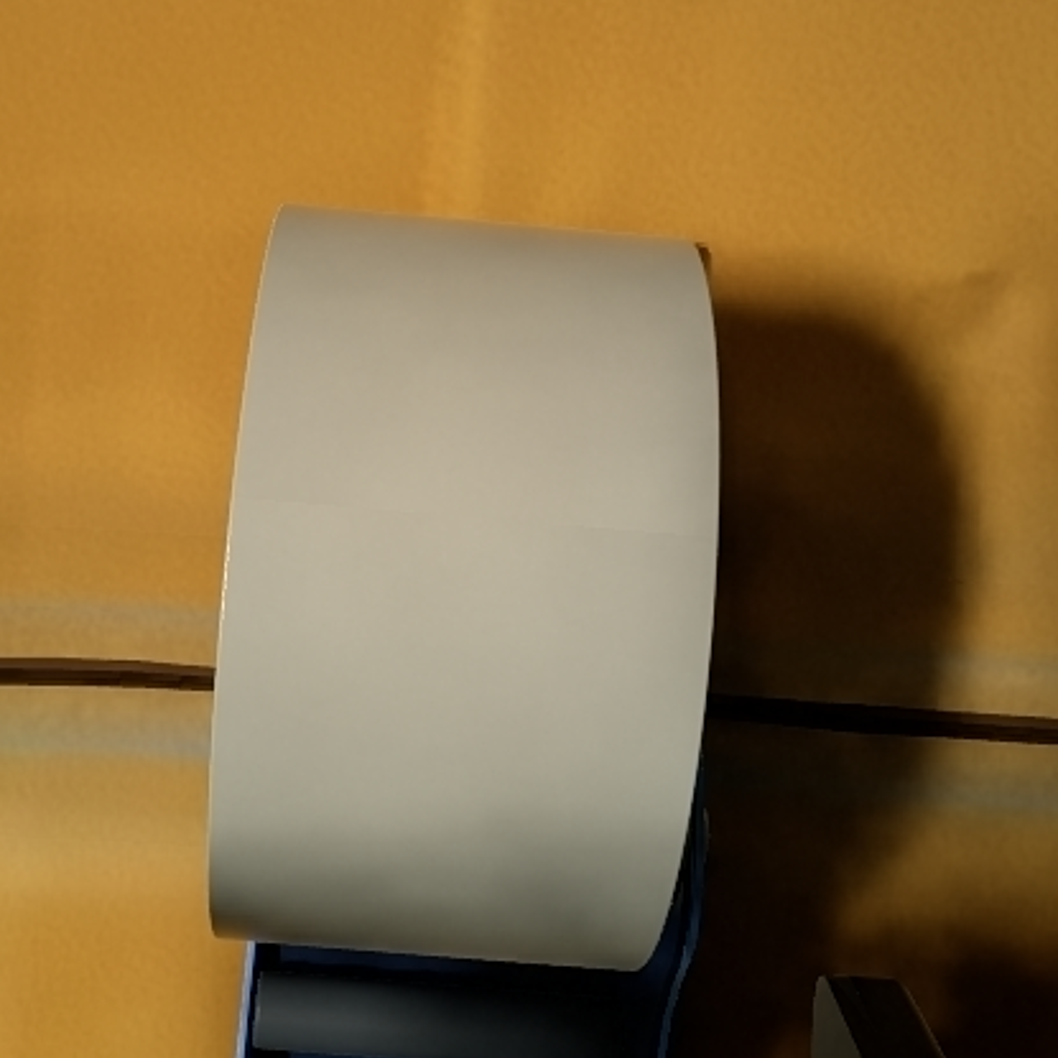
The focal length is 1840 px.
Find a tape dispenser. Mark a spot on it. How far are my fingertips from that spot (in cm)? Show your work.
Where the fingertips would meet: pixel (281, 1014), depth ≈ 16.0 cm
Tape dispenser: pixel (551, 857), depth ≈ 18.6 cm
Forward = object depth - fingertip depth = 18.6 - 16.0 = 2.6 cm
Right of the fingertips ≈ 2.5 cm
Down from the fingertips ≈ -0.7 cm
Total distance = √(forward² + right² + down²) = √(2.6² + 2.5² + (-0.7)²) = 3.7 cm
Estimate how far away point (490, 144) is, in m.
0.272
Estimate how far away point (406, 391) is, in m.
0.184
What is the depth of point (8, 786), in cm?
27.3
